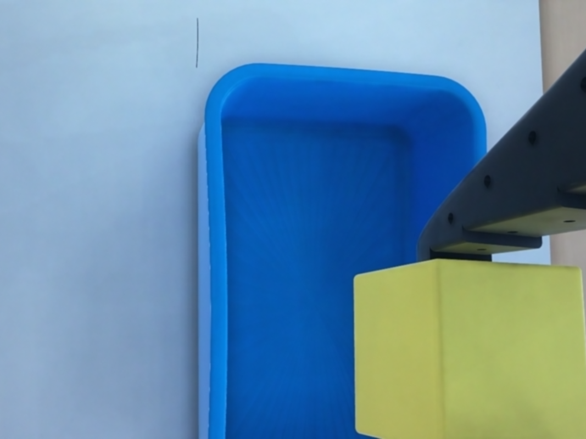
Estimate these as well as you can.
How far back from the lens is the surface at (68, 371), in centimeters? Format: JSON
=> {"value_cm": 16.7}
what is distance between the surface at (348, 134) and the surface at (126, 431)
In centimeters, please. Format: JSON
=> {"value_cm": 9.1}
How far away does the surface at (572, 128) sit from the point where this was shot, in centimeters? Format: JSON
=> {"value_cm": 7.9}
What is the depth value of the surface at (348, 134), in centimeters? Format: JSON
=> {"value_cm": 18.9}
